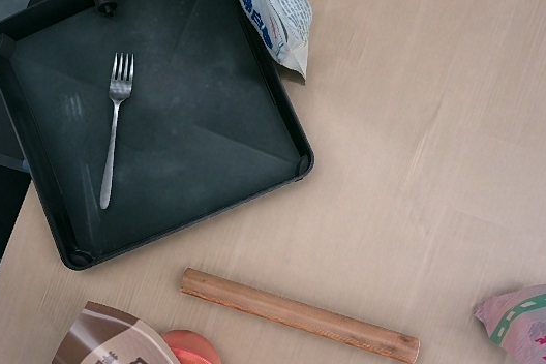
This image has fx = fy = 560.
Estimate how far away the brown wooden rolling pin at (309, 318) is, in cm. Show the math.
Actual size ≈ 24.1 cm
Edge pixels: (182, 279), (417, 352)
Size in pixels = √((417 − 182)² + (352 − 279)²) = 246 px
Depth = focal length × actual size / size in pixels = 560 × 24.1 / 246 = 54.9 cm
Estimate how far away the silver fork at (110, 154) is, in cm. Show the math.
Actual size ≈ 14.3 cm
Edge pixels: (102, 208), (122, 79)
Size in pixels = √((122 − 102)² + (208 − 79)²) = 131 px
Depth = focal length × actual size / size in pixels = 560 × 14.3 / 131 = 61.1 cm
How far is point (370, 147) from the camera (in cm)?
59.0
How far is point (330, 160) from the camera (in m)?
0.59
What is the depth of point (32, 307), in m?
0.62
